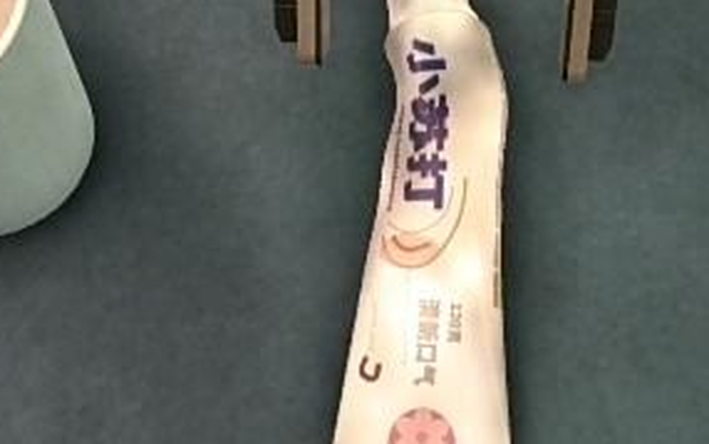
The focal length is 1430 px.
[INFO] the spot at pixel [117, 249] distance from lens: 0.46 meters
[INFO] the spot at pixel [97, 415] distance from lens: 0.44 meters
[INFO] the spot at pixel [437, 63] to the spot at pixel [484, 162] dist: 0.04 meters
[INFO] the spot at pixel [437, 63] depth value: 0.44 meters
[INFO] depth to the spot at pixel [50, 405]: 0.45 meters
